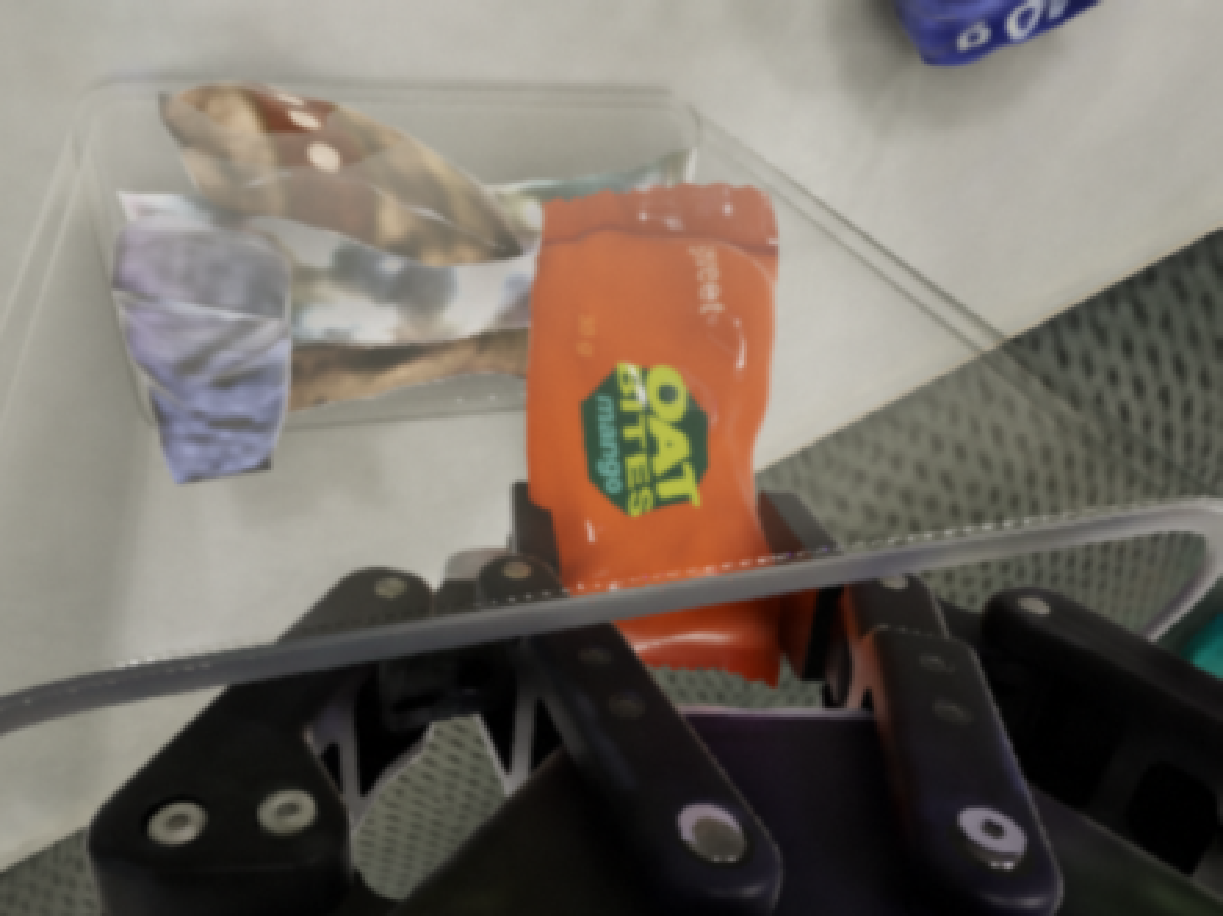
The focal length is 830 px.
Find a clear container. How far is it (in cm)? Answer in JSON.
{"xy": [380, 480], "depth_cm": 8.1}
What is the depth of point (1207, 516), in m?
0.096
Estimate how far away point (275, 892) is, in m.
0.075
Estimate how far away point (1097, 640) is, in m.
0.113
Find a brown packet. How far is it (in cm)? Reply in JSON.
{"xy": [258, 103], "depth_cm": 15.1}
